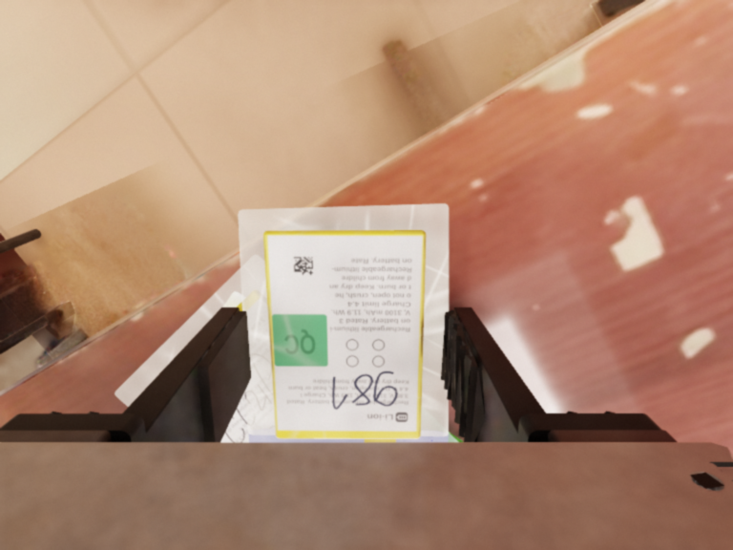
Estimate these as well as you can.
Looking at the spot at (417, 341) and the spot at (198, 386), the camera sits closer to the spot at (198, 386).
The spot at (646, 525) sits 69 mm from the camera.
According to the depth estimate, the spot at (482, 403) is 133 mm from the camera.
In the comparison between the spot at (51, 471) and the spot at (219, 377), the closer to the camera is the spot at (51, 471).
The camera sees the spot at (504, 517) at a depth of 70 mm.
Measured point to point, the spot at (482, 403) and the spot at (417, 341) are 52 mm apart.
